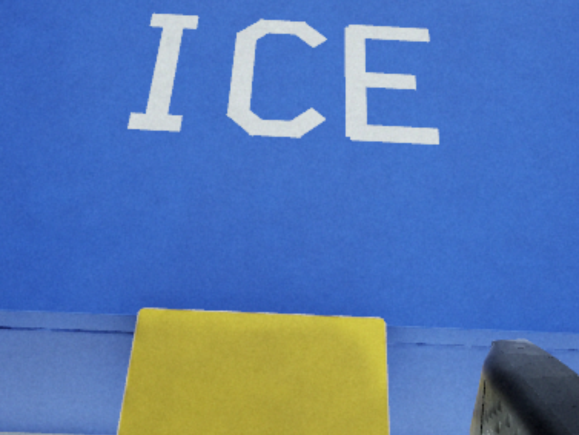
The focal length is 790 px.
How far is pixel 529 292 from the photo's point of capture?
0.133 metres

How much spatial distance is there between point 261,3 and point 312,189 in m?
0.054

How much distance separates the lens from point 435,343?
133 millimetres

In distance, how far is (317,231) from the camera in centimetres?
14.0

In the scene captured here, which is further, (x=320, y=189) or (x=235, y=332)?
(x=320, y=189)

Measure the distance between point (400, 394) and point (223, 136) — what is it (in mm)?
60

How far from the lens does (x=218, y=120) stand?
0.156 metres

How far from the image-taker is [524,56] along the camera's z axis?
0.556ft

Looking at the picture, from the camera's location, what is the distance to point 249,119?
156 millimetres

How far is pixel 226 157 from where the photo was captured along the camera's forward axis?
150 millimetres

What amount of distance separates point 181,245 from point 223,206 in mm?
11

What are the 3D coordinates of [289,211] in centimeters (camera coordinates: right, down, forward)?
(0.0, -0.1, 14.2)

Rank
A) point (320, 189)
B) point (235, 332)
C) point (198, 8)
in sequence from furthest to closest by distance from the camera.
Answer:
point (198, 8) → point (320, 189) → point (235, 332)

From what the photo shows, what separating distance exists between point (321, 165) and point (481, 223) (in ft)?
0.103

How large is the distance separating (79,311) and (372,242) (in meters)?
0.051

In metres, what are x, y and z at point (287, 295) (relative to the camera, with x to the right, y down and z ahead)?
(0.000, 0.013, 0.132)

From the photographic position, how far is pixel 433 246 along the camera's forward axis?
138 millimetres

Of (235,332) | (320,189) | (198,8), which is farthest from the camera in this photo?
(198,8)

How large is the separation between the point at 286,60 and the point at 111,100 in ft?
0.120

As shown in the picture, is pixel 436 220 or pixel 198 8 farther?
pixel 198 8

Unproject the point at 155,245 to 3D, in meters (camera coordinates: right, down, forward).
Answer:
(-0.023, 0.005, 0.137)

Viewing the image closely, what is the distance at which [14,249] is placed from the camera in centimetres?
13.6
